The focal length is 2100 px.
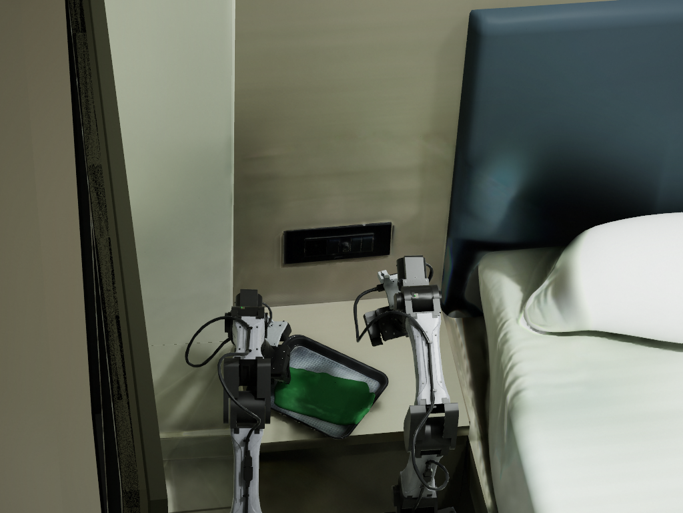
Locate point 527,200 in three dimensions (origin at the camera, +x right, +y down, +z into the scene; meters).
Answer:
(0.394, -0.119, 4.443)

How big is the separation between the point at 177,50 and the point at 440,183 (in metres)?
0.74

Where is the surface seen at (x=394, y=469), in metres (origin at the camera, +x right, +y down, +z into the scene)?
(0.113, 0.454, 4.483)

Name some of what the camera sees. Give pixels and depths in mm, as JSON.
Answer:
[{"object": "green cloth", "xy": [308, 392], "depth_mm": 4428}, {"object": "black wall switch plate", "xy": [367, 246], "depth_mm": 4508}, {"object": "tray", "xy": [299, 353], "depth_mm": 4515}]

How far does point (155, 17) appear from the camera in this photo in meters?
3.88

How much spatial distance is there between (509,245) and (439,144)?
326 millimetres

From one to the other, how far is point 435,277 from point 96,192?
6.412ft

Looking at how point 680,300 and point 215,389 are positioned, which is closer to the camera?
point 680,300

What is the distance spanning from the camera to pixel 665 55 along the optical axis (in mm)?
4211

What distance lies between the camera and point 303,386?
444.0 centimetres

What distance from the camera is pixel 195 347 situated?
14.901ft

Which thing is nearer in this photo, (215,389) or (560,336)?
(560,336)

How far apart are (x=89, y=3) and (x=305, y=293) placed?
177.3 centimetres

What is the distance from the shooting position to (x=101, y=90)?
9.103ft

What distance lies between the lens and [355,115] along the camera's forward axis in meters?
4.25

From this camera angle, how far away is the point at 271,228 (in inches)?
174.83

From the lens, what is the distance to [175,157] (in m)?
4.14
